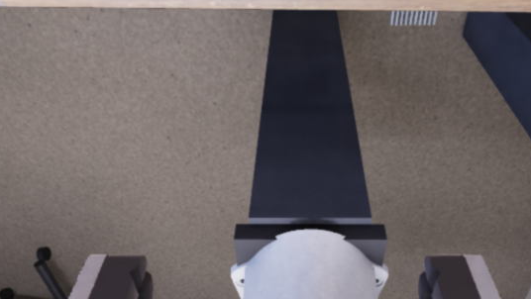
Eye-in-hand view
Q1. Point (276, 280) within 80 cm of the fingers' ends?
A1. yes

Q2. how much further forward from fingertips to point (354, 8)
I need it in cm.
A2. around 29.4 cm

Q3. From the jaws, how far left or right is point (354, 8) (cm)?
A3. right: 5.2 cm

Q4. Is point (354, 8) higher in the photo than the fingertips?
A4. yes

